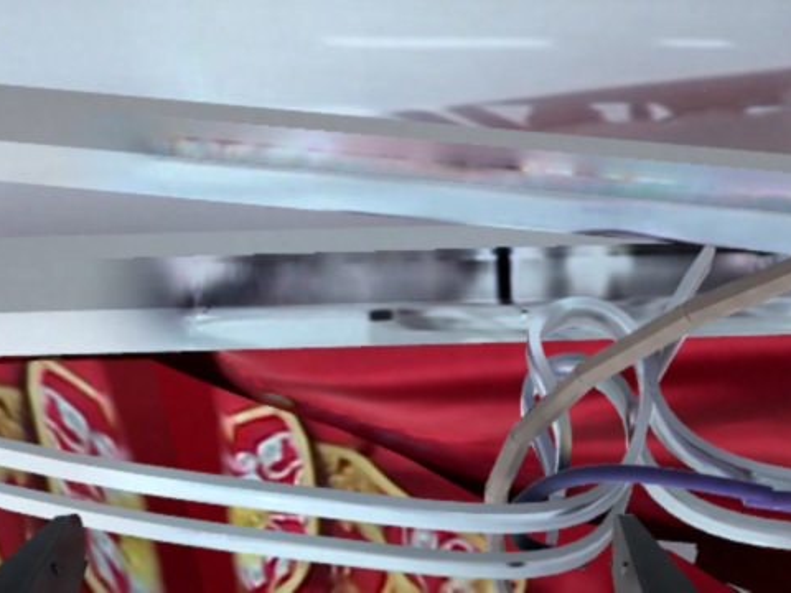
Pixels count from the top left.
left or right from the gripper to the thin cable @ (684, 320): right
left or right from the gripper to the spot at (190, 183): left
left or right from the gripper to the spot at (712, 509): right
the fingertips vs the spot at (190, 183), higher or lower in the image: lower
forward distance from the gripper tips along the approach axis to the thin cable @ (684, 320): 148mm
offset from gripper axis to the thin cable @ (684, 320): right by 65mm; down by 50mm
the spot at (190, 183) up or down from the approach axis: down
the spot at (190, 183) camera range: 350mm
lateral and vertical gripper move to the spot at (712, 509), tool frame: right by 84mm; down by 124mm
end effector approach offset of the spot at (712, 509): 178mm
